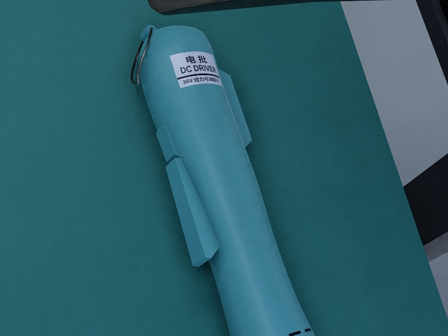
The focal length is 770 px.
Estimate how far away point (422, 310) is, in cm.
36.9
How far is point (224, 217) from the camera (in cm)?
32.5
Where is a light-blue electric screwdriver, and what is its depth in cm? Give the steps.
Position in the image: (201, 126)
Edge pixels: (174, 199), (254, 172)
Size in the image = √((254 - 174)² + (199 - 172)²) = 84 px
Physical size ≈ 3.7 cm
Distance from the camera = focal length × physical size / size in the image = 770 × 3.7 / 84 = 33.9 cm
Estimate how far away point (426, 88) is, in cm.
155.4
